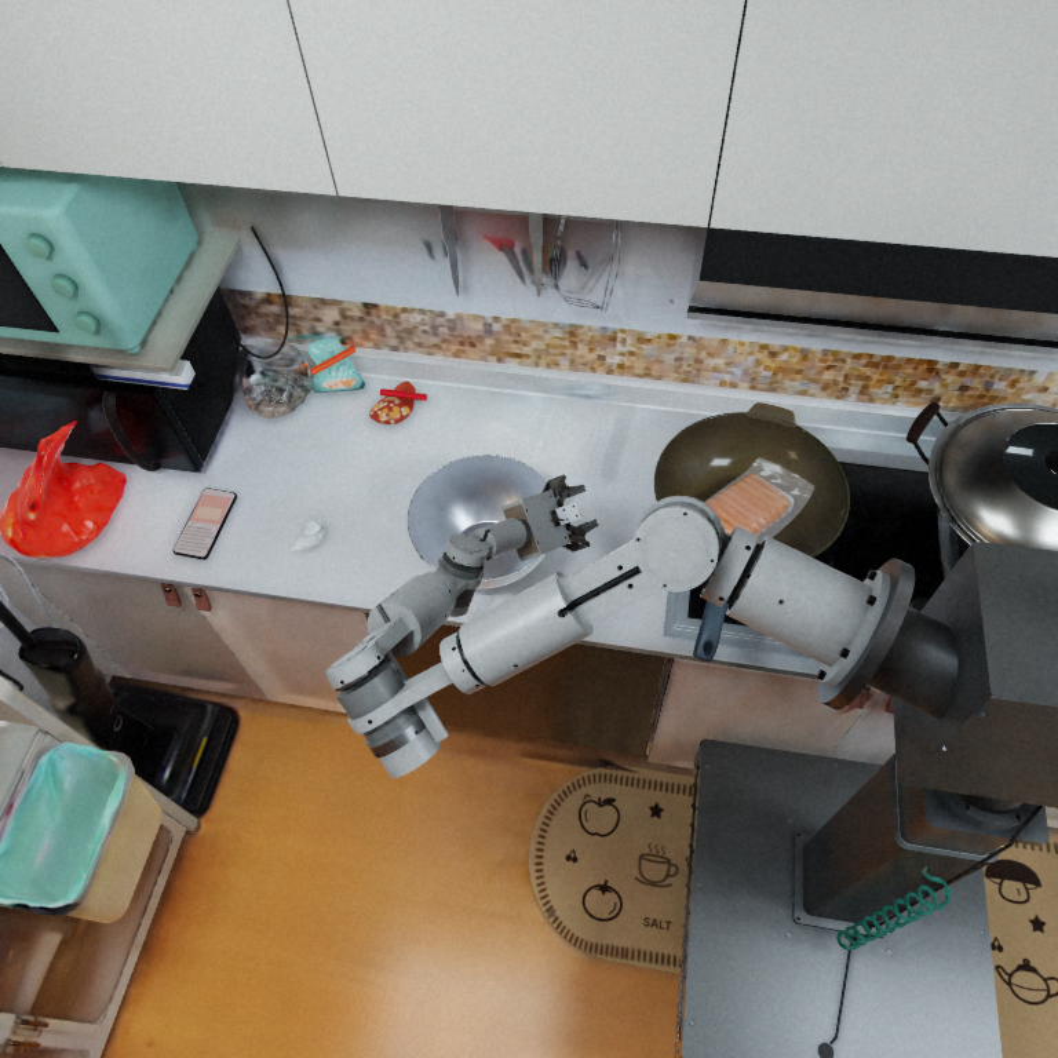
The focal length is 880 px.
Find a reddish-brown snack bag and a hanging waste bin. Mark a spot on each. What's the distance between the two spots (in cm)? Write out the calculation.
Reddish-brown snack bag: at (398, 408), depth: about 191.9 cm
Hanging waste bin: at (94, 810), depth: about 174.9 cm
Gap in the image plane: about 100.8 cm
Depth gap = 191.9 - 174.9 = 17.0 cm
Total distance = sqrt(gap in the image plane^2 + depth gap^2) = sqrt(100.8^2 + 17.0^2) = 102.2 cm
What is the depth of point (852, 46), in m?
0.89
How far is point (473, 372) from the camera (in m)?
1.94
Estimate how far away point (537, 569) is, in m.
1.72
